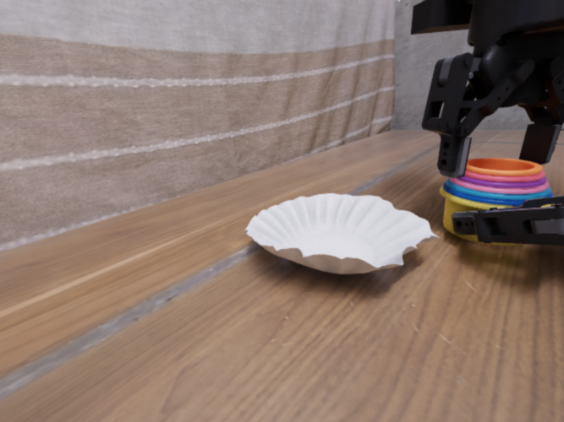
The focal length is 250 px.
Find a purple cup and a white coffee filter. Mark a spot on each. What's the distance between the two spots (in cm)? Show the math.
Purple cup: at (463, 179), depth ≈ 25.3 cm
White coffee filter: at (348, 237), depth ≈ 28.9 cm
Gap across the image ≈ 11.9 cm
Depth gap = 28.9 - 25.3 = 3.6 cm
Total distance = √(gap across the image² + depth gap²) = √(11.9² + 3.6²) = 12.4 cm
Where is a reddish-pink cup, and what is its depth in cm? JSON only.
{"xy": [541, 174], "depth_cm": 22.7}
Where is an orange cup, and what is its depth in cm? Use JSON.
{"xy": [525, 168], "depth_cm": 24.9}
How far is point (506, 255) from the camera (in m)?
0.24
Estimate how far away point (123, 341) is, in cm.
18.9
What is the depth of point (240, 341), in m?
0.18
